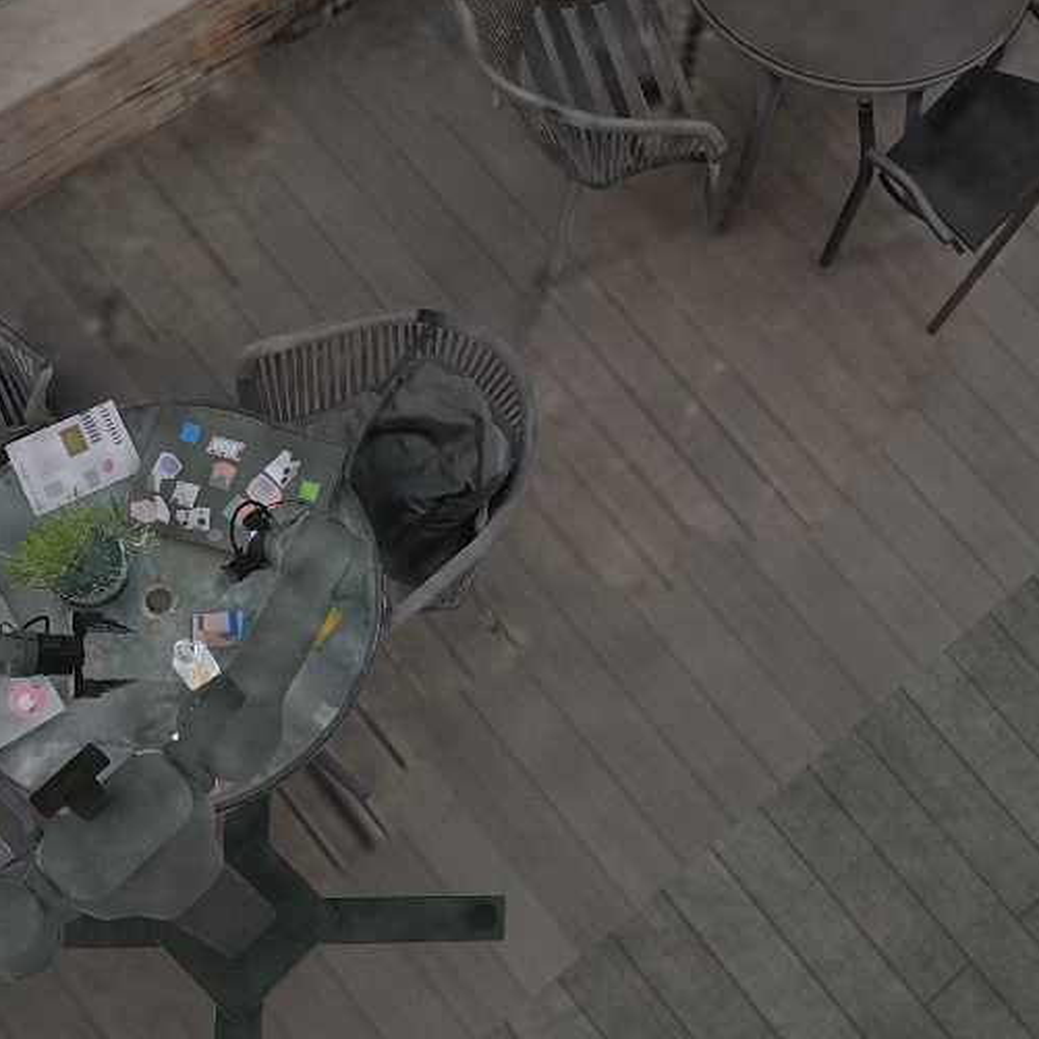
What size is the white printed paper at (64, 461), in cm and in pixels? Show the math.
True size ≈ 20.5 cm
Edge pixels: (20, 481), (128, 433)
Size in pixels = √((128 − 20)² + (481 − 433)²) = 118 px
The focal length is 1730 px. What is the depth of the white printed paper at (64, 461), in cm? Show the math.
Depth = focal length × true size / size in pixels = 1730 × 20.5 / 118 = 300.6 cm
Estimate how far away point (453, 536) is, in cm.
326.6
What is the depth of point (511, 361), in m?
3.267
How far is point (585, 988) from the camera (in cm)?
360.4
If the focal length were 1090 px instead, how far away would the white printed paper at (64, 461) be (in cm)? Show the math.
Depth = focal length × true size / size in pixels = 1090 × 20.5 / 118 = 189.4 cm
